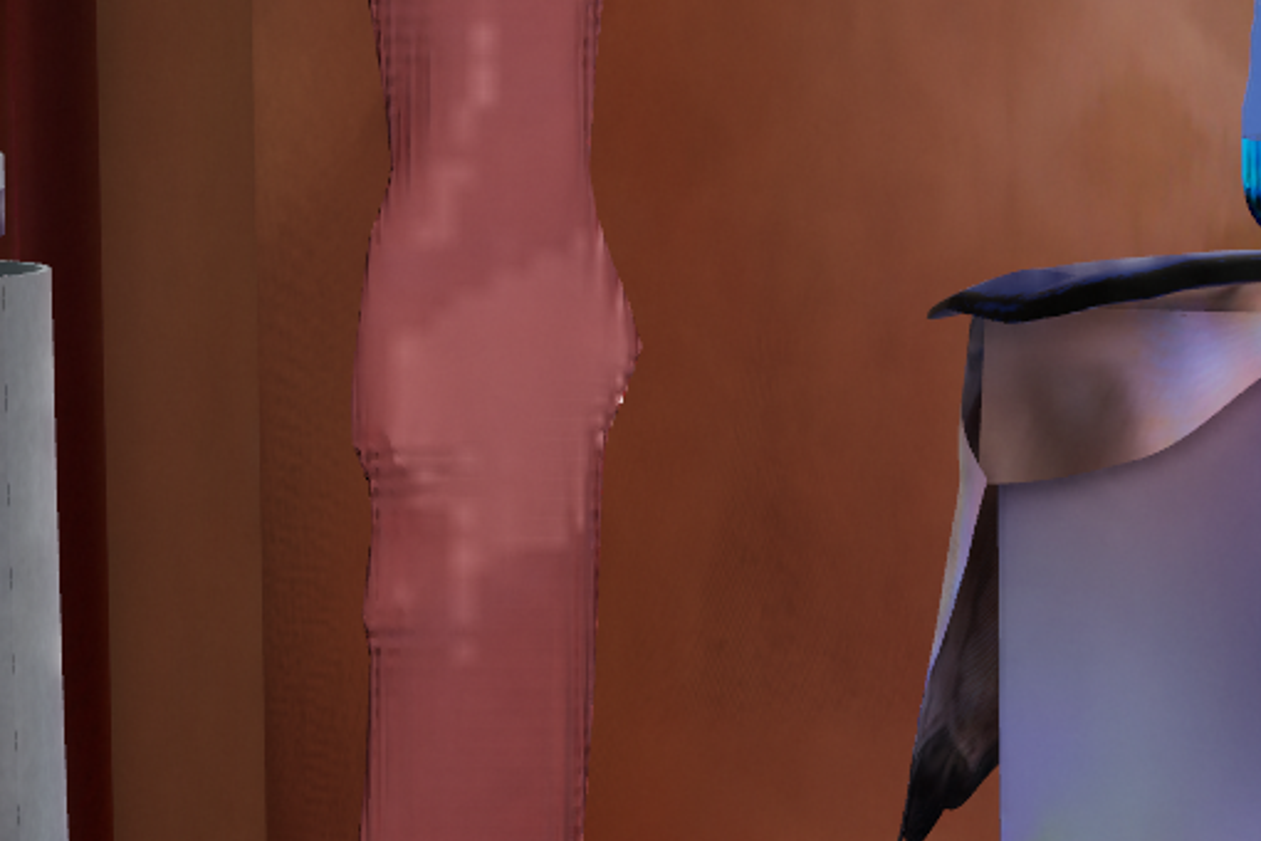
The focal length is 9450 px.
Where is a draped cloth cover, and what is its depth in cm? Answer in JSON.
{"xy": [1069, 419], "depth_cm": 339.3}
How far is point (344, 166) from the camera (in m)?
3.87
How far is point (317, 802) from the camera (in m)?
3.91
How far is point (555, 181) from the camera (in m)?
3.67
